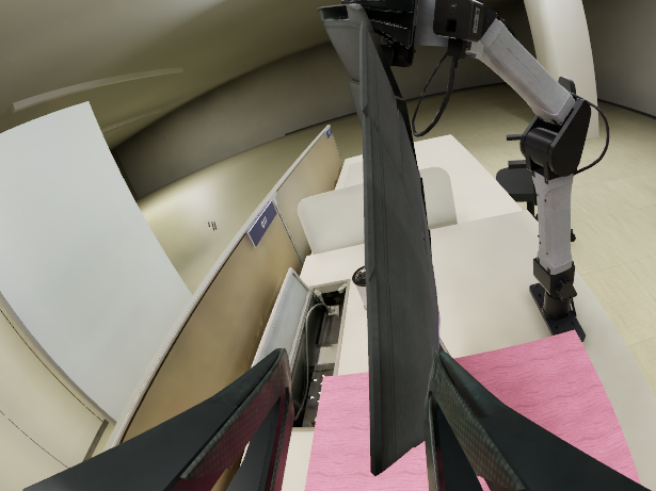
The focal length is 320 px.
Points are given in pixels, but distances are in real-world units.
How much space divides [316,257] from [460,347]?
2.197 feet

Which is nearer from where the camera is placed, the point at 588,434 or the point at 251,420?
the point at 251,420

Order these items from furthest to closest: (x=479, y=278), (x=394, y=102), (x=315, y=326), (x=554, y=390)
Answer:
(x=315, y=326)
(x=479, y=278)
(x=554, y=390)
(x=394, y=102)

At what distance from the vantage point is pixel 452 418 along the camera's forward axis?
6.0 centimetres

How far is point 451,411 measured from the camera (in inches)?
2.43

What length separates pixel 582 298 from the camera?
582 millimetres

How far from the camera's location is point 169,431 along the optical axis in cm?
4.6

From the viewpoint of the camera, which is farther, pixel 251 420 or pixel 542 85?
pixel 542 85

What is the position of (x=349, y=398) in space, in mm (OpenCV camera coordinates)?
(33, 257, 495)

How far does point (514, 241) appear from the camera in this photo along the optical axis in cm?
86.1

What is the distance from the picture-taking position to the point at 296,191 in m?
1.35

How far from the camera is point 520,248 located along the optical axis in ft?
2.70

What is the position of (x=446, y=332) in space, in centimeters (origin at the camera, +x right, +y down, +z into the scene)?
(26.7, 19.8, 67.5)

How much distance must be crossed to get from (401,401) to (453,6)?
1.019ft

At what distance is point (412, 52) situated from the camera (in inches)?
11.21

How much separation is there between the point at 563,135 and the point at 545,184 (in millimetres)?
91

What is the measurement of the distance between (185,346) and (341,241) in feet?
2.34
